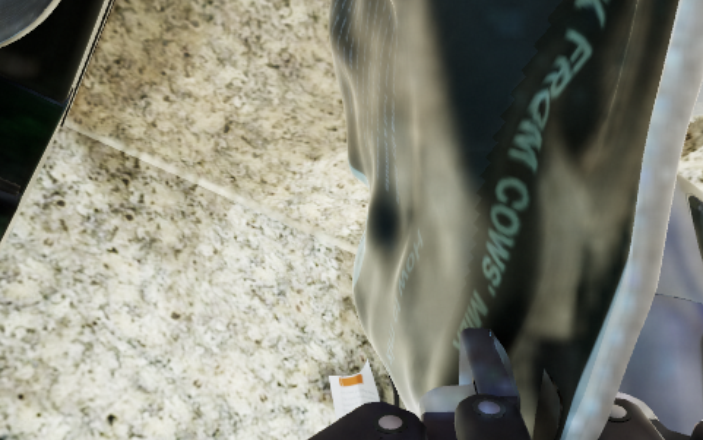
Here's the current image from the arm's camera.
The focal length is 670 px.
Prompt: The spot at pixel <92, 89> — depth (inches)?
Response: 21.6 inches

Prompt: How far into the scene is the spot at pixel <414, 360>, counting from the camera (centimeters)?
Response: 22.6 centimeters

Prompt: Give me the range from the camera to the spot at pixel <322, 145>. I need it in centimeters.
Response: 58.0 centimeters

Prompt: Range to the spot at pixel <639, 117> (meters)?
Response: 0.090 meters

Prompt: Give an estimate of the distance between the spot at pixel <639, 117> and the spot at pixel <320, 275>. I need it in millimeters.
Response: 567 millimeters

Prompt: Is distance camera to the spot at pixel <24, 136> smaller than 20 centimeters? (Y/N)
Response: N

